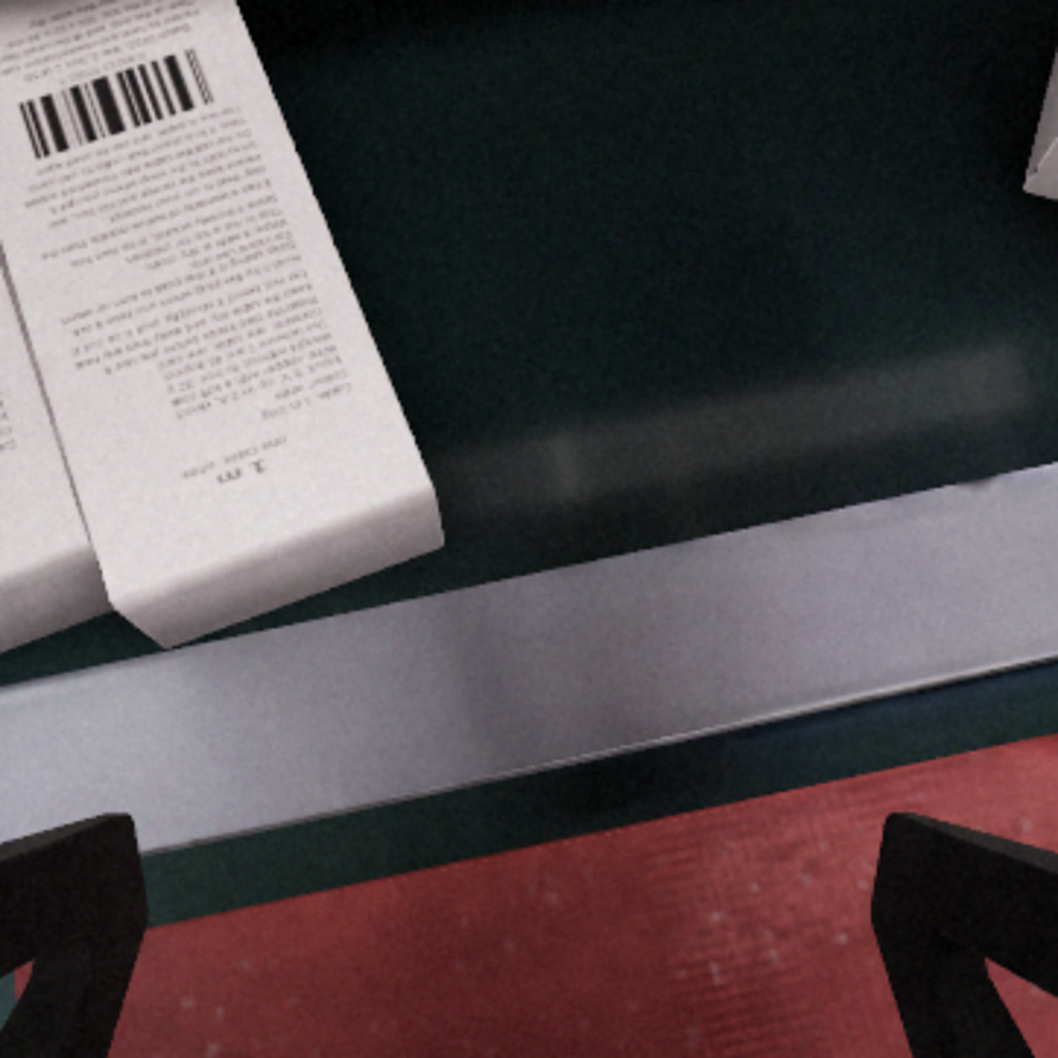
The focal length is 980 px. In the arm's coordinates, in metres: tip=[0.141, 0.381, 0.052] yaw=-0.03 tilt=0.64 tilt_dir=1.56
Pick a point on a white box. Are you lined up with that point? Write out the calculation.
White box: pixel (83, 83)
Where the gripper would land, going straight down: (513, 888)
Offset right in the image ≈ -0.091 m
Offset up in the image ≈ 0.164 m
Image right, in the arm's axes = (cos(yaw), sin(yaw)) = (cos(-0.03), sin(-0.03)) = (1.000, -0.030)
Image up, in the arm's axes = (-sin(yaw), cos(yaw)) = (0.030, 1.000)
Move = offset right × image right + offset up × image up = -0.091 × (1.000, -0.030) + 0.164 × (0.030, 1.000) = (-0.086, 0.167) m
New position = tip + move = (0.141, 0.381) + (-0.086, 0.167) = (0.055, 0.548) m
Distance to move = √((-0.086)² + 0.167²) = 0.188 m
Lined up (within 0.02 m)? 0.188 ≥ 0.02, so no
